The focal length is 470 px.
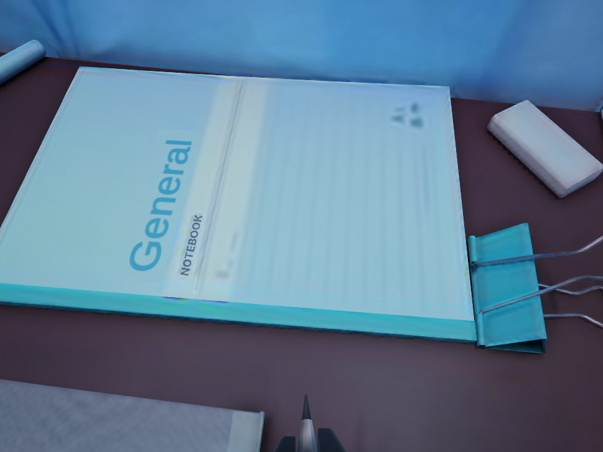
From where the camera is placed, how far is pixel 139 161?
230mm

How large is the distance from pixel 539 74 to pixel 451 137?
2.50 inches

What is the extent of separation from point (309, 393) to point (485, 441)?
0.065 m

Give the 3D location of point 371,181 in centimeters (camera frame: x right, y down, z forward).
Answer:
(3.4, -2.1, 22.3)

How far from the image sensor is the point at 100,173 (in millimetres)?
227

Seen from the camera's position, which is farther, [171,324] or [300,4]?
[300,4]

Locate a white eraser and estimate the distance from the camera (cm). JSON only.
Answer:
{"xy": [559, 174], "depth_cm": 21.7}

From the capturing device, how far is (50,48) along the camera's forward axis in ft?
0.944

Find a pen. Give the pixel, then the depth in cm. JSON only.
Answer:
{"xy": [37, 50], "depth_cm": 27.1}

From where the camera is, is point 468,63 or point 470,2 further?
point 468,63

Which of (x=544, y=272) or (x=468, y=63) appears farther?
(x=468, y=63)

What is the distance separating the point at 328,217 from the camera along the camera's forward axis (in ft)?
0.698

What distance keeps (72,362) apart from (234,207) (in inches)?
3.63

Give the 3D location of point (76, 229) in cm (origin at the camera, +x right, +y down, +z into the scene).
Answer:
(-10.2, 0.1, 21.0)

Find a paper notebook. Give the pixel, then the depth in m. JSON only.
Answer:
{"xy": [98, 189], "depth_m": 0.222}

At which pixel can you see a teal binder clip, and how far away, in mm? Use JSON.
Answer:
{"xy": [507, 268], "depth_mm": 191}

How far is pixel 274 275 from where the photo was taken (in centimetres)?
19.8

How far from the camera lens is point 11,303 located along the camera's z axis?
0.194 m

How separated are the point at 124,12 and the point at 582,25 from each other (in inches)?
9.22

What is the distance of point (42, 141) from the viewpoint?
245 millimetres

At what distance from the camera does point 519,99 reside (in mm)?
264
